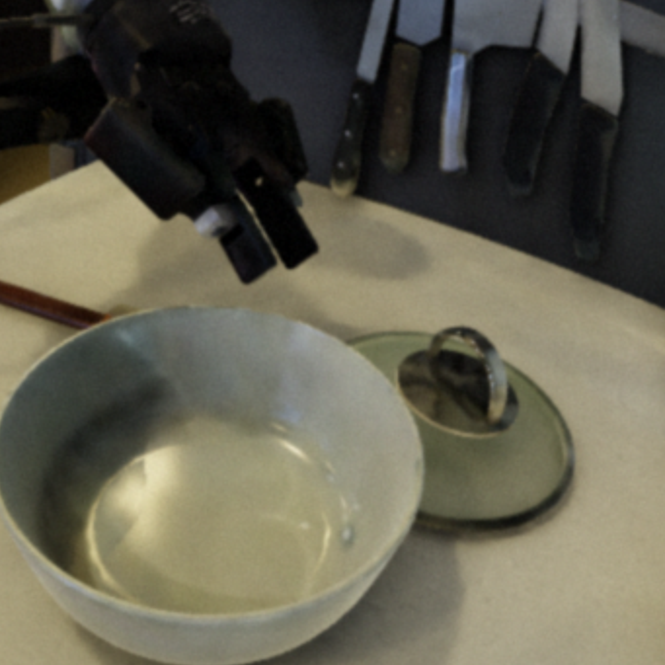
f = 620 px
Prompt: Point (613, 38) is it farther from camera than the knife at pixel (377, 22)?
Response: no

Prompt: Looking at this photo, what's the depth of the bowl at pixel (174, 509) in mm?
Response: 283mm

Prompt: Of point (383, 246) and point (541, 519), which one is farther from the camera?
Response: point (383, 246)

